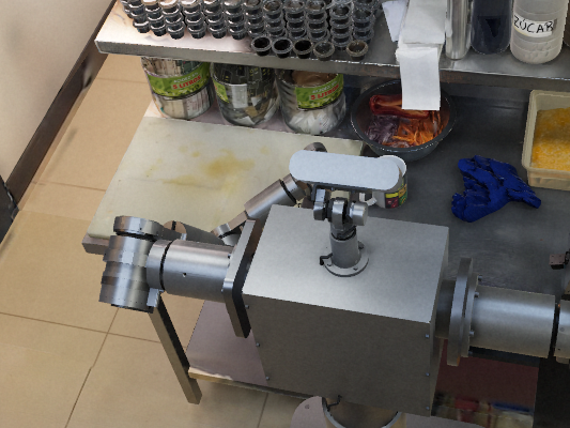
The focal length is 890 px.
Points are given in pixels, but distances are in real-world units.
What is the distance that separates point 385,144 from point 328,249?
87.1cm

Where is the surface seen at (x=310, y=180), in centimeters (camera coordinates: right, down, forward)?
(3.6, -4.7, 124.1)

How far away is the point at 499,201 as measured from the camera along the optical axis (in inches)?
79.63

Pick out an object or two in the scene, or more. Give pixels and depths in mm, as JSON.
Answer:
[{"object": "sugar jar", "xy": [538, 46], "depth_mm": 1768}, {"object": "blue cloth", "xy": [481, 184], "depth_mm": 2052}]

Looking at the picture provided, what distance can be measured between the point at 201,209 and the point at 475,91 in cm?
75.0

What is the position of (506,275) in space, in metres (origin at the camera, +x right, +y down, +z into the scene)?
(0.476, 0.132, 1.920)

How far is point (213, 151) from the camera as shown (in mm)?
2241

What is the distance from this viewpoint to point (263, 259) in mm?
1354

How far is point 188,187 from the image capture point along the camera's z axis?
2173 millimetres

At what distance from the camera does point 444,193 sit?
208.4cm

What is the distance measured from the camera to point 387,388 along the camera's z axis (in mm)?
1432

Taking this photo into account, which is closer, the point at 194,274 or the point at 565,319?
the point at 565,319

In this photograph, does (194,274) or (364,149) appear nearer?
(194,274)

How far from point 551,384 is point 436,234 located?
1.376 metres

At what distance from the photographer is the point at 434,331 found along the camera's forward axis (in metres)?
1.340

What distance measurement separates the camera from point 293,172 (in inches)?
49.16

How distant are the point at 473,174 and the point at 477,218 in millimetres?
106
